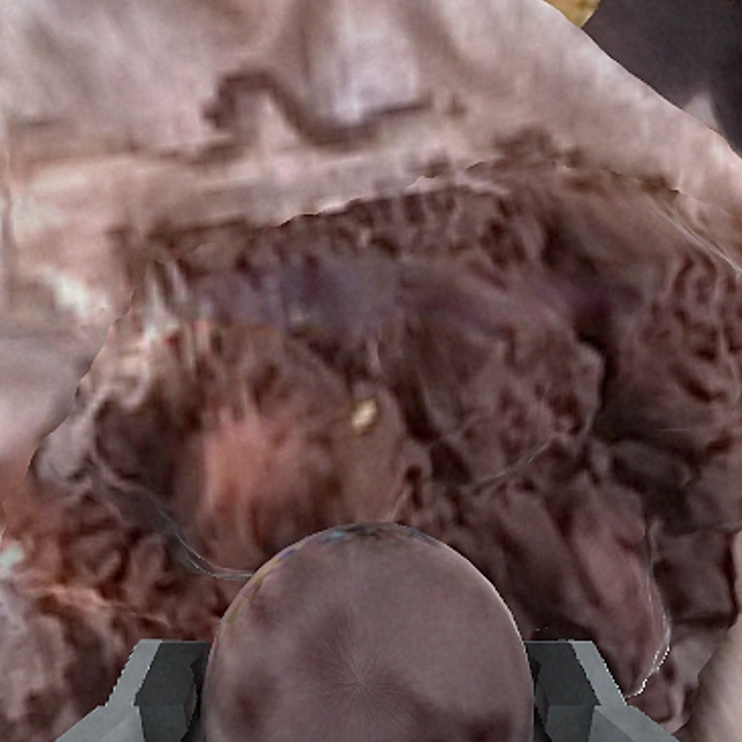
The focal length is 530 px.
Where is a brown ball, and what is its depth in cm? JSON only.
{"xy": [429, 738], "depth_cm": 8.5}
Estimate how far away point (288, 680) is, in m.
0.09
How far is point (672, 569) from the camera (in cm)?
19.6
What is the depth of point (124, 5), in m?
0.18
